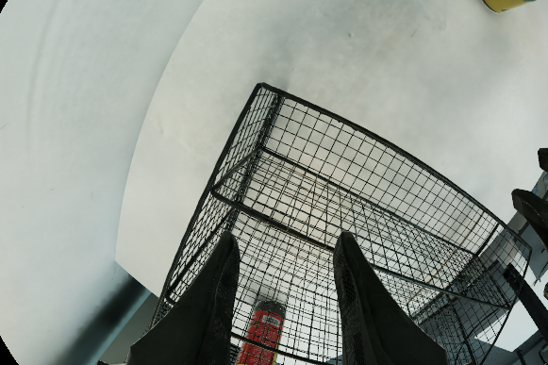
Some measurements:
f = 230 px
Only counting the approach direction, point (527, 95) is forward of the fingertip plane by 0.16 meters.
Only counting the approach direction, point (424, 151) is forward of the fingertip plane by 0.15 meters.
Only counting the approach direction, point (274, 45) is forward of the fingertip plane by 0.22 meters.
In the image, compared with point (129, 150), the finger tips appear lower.
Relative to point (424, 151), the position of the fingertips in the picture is lower.
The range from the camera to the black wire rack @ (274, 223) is 0.13 meters.
